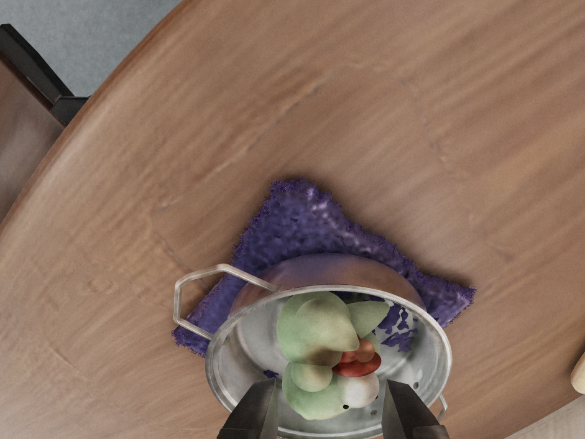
required jaw opening for the light green toy near <316, 333>: 4 cm.
sensor-to-light green toy near <316, 333> distance: 14 cm.
